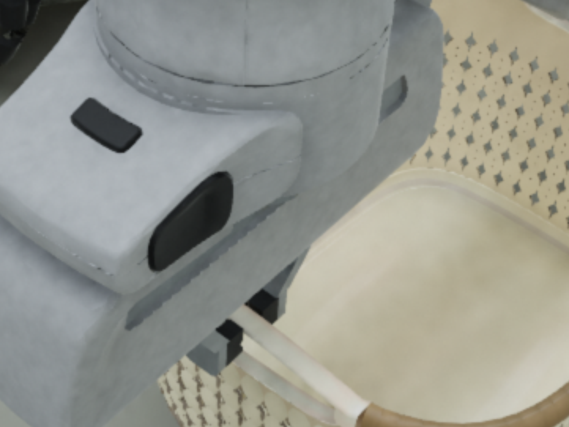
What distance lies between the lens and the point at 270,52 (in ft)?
1.136

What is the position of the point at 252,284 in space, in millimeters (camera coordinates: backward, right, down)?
(-448, -11, 24)

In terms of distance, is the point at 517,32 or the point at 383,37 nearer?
the point at 383,37

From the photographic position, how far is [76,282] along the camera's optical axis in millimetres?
368

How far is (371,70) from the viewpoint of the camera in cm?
37.4

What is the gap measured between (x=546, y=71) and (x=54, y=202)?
0.415 metres

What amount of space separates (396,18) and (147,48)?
0.126 metres

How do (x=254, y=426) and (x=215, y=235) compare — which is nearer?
(x=215, y=235)

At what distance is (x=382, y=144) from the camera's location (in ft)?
1.560

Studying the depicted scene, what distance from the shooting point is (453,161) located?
0.772m

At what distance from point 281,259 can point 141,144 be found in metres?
0.111

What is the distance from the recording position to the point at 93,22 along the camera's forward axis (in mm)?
381

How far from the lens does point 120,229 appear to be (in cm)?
34.5

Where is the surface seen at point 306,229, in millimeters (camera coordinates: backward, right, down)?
(-460, 8, 6)

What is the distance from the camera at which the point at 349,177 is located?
467mm

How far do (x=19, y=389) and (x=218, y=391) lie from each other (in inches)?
6.77

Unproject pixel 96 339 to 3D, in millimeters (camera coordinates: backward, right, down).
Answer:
(-369, -53, 35)

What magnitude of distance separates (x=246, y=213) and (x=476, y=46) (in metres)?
0.376

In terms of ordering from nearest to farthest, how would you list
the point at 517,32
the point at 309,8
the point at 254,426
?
the point at 309,8, the point at 254,426, the point at 517,32

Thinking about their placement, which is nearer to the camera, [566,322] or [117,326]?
[117,326]

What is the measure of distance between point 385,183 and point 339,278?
0.079m

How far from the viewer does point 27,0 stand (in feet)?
2.833

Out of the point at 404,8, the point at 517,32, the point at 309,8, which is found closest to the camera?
the point at 309,8
